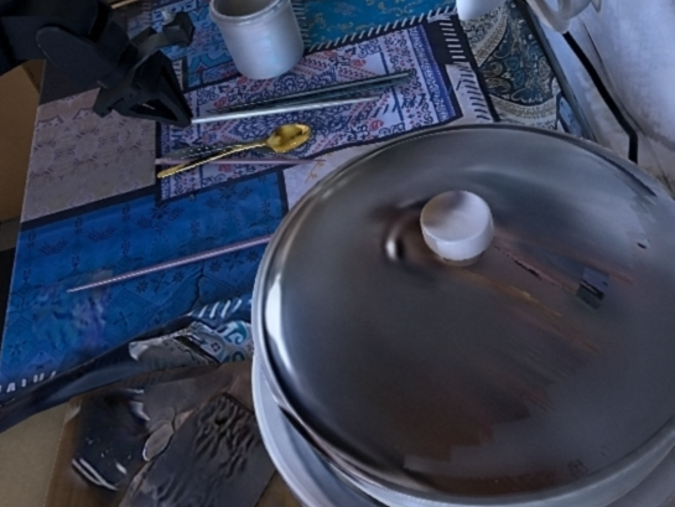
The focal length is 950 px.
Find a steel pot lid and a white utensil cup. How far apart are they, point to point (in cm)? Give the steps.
Steel pot lid: at (560, 321), depth ≈ 45.7 cm
White utensil cup: at (245, 31), depth ≈ 107.0 cm
Offset in the image plane ≈ 26.4 cm
Depth offset = 107.0 - 45.7 = 61.3 cm
Total distance = √(offset in the image plane² + depth offset²) = √(26.4² + 61.3²) = 66.7 cm
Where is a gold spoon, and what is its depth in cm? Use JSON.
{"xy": [278, 140], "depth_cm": 102.5}
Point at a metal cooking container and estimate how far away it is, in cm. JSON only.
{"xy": [579, 505], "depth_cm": 43.9}
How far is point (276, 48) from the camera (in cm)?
109.4
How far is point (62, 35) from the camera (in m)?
0.95
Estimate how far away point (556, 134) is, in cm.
57.0
